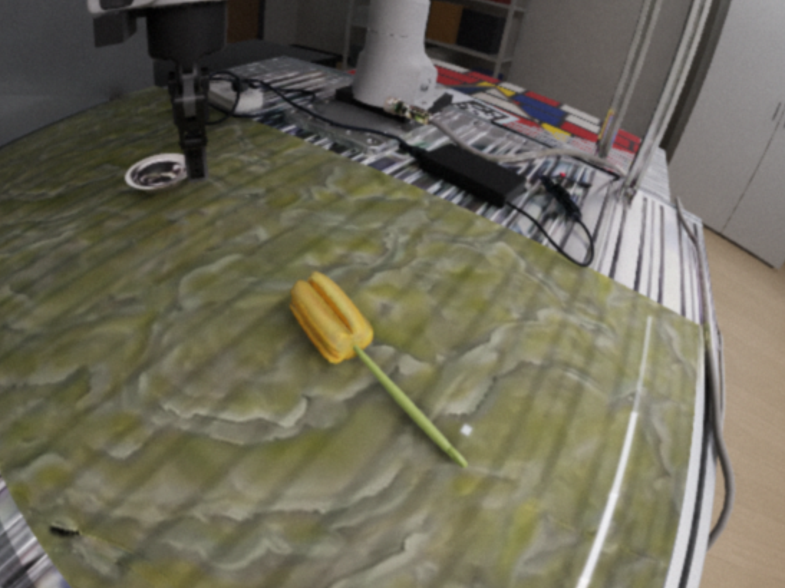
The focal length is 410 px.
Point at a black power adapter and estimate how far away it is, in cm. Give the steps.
Position in the image: (439, 159)
Opposite edges: (418, 146), (518, 196)
Size in the image = sqrt((518 - 418)^2 + (196 - 146)^2) = 112 px
Actual size: about 17.9 cm
Depth = focal length * actual size / size in the image = 410 * 17.9 / 112 = 65.5 cm
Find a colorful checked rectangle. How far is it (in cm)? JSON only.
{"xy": [505, 93], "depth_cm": 149.4}
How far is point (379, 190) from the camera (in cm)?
57.6
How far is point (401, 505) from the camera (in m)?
0.257
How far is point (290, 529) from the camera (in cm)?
23.0
